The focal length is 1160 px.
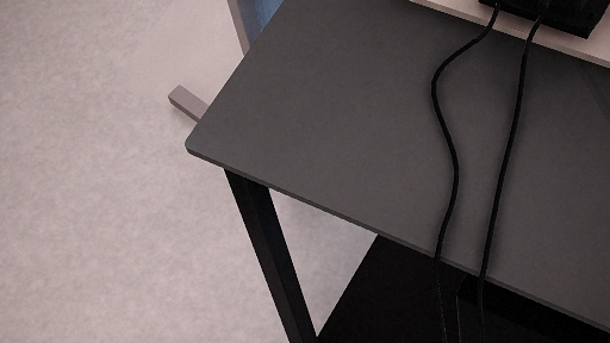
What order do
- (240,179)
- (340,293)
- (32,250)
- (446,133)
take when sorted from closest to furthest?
(446,133) < (240,179) < (340,293) < (32,250)

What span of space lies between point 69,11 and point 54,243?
18.60 inches

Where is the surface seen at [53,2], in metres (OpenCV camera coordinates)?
(-0.452, -0.302, 2.078)

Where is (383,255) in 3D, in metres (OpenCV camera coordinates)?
(0.102, 0.110, 1.514)

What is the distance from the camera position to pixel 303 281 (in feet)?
5.610

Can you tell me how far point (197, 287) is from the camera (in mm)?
1730

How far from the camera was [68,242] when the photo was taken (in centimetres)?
180.4

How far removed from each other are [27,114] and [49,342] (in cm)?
42.8

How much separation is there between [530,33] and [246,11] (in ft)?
1.716

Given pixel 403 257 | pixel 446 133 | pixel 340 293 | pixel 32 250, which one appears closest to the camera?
pixel 446 133

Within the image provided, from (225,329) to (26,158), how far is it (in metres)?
0.474

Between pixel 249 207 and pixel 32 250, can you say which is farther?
pixel 32 250

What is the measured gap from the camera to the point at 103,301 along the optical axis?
5.708 ft

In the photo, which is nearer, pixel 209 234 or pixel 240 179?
pixel 240 179

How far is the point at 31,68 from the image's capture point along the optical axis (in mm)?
2003

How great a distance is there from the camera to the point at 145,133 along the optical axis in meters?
1.894

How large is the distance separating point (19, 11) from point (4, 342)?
64.9cm

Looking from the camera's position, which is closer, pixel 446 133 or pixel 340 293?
pixel 446 133

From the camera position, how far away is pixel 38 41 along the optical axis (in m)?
2.034

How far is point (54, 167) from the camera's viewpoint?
1885 millimetres

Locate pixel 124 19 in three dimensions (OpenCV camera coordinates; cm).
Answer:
(-31.6, -26.6, 203.2)

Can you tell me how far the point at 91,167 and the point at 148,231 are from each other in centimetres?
16.5

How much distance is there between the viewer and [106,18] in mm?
2040
